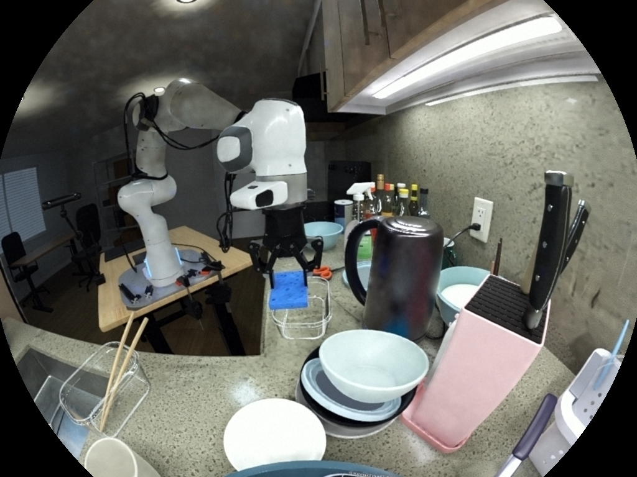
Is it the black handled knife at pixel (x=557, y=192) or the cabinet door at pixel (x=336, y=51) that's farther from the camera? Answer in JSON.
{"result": "cabinet door"}

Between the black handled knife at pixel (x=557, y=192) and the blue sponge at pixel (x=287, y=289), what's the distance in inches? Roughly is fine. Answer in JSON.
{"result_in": 17}

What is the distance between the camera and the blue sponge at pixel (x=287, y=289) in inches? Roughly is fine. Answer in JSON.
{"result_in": 17}

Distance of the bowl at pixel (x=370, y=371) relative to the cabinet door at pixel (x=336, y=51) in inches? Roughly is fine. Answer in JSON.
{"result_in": 41}

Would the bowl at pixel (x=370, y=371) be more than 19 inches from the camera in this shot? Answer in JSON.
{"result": false}

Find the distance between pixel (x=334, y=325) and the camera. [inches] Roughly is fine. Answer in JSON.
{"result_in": 19}

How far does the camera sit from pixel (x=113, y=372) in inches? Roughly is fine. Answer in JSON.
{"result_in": 9}

